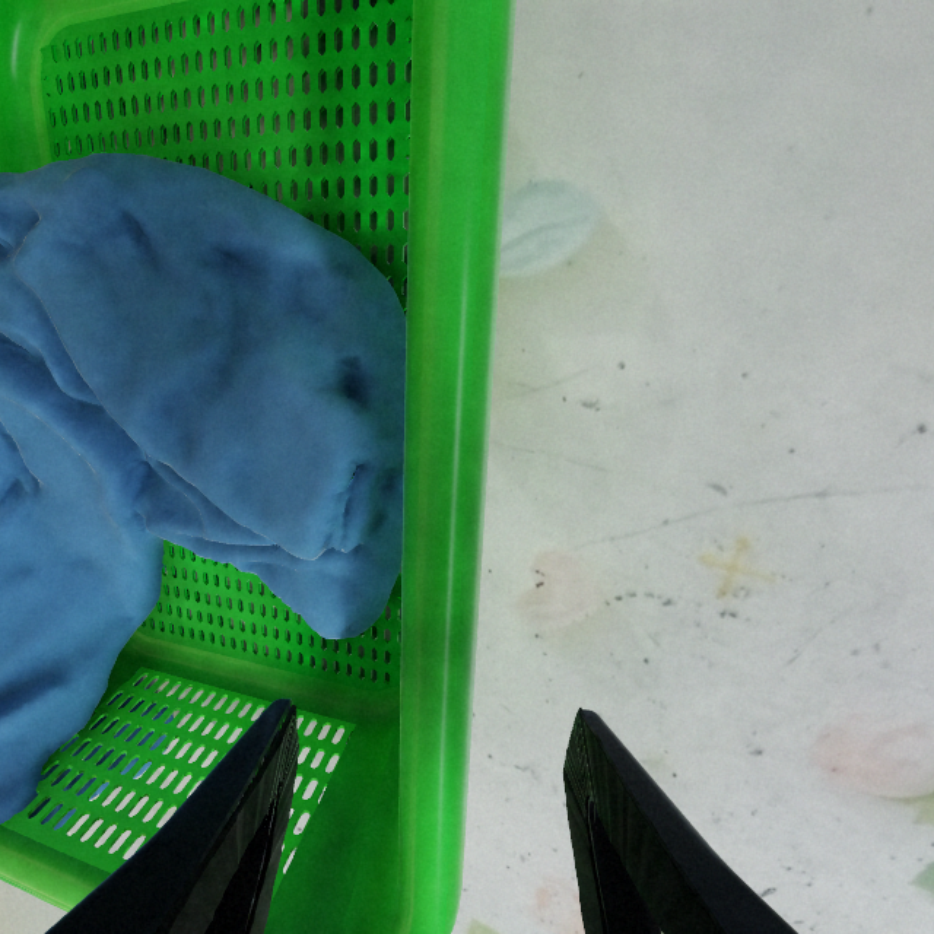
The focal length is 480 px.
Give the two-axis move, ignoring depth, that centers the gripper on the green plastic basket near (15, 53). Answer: left by 181 millimeters, up by 164 millimeters
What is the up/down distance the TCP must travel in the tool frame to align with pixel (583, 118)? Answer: up by 127 millimeters
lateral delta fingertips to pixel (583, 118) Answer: right by 49 millimeters
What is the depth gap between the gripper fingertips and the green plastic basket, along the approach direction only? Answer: 194 millimeters
